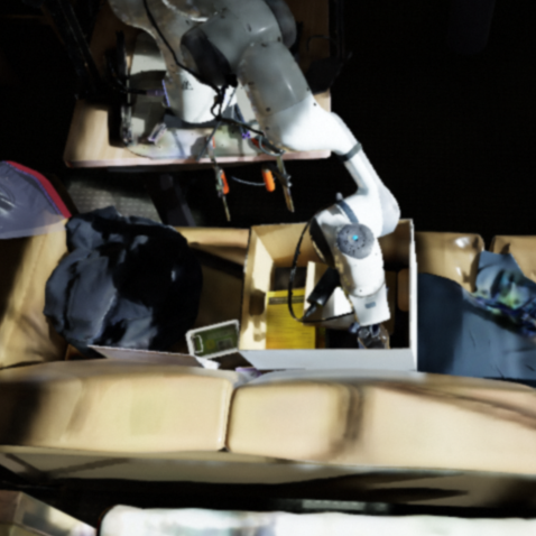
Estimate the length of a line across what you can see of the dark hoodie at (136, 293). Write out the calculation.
True size ≈ 39.1 cm
Opposite edges: (55, 267), (198, 313)
Size in the image = √((198 − 55)² + (313 − 267)²) = 150 px
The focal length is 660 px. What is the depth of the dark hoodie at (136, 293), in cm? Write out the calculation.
Depth = focal length × true size / size in the image = 660 × 39.1 / 150 = 172.0 cm
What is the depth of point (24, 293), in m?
1.58
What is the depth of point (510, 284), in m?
1.74
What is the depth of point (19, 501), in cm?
98.2
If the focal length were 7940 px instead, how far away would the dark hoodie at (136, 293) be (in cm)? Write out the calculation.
Depth = focal length × true size / size in the image = 7940 × 39.1 / 150 = 2069.7 cm
